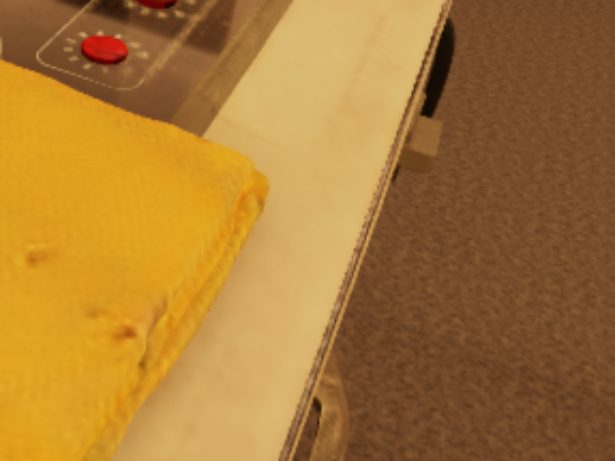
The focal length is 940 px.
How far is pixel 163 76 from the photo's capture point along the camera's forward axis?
0.778 feet

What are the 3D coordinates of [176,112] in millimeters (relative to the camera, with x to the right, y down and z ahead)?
(-32, -29, 226)

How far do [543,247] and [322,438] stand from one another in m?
1.020

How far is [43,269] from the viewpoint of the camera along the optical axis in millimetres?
162

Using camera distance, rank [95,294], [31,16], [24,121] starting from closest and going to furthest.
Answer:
1. [95,294]
2. [24,121]
3. [31,16]

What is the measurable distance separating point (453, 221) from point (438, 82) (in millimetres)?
855

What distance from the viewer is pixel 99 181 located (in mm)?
184

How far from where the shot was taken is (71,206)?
176 mm

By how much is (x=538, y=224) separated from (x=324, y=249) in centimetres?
120.2

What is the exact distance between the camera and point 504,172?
56.99 inches

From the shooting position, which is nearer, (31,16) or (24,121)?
(24,121)

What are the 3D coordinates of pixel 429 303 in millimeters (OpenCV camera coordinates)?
(148, 89, 1184)

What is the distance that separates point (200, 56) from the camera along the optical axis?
24.8 centimetres

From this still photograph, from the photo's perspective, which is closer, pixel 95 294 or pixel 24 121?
pixel 95 294

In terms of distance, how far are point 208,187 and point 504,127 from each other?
1.406 m

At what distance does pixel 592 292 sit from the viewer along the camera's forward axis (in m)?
1.276

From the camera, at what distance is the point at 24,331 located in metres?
0.151

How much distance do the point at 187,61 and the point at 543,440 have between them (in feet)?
2.963

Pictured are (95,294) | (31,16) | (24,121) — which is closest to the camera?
(95,294)

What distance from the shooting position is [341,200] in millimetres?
222

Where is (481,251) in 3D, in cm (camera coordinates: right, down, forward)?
(22.8, 2.8, 128.7)

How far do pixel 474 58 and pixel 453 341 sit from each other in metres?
0.726
